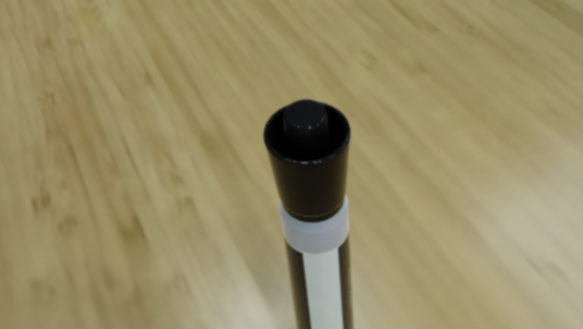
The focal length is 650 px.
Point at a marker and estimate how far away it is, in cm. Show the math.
Position in the image: (331, 276)
Opposite edges: (292, 296), (352, 292)
Apparent span = √((352 − 292)² + (296 − 292)²) = 60 px
True span ≈ 1.6 cm
Distance from the camera = focal length × true span ÷ apparent span = 650 × 1.6 ÷ 60 = 17.3 cm
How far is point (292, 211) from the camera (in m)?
0.148
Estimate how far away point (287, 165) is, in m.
0.133
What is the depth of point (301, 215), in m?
0.146
